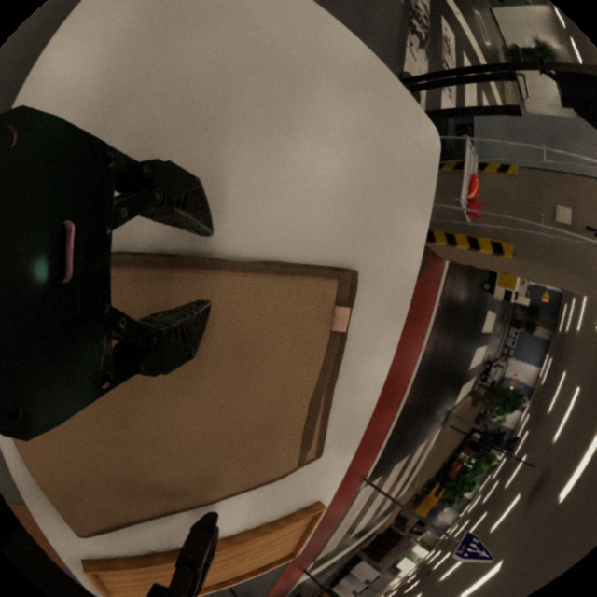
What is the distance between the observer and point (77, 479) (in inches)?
6.40

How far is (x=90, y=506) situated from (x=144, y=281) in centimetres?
27.5

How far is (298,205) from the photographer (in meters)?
0.27

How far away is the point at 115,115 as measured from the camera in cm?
13.8

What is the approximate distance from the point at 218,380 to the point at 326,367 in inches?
5.69

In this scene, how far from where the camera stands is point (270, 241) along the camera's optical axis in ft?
0.85

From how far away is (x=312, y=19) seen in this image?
0.20m

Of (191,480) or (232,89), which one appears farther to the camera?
(191,480)

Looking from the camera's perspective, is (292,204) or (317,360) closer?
(292,204)

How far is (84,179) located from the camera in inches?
2.06

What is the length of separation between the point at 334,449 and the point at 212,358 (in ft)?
1.12

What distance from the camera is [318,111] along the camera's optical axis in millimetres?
249

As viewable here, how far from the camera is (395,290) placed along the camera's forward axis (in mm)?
424

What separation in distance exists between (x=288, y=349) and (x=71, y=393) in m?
0.25

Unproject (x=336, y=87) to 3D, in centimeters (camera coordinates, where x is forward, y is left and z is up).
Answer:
(25.2, -4.6, 25.5)

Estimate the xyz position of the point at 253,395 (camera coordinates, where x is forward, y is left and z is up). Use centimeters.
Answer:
(28.0, 5.0, -10.6)
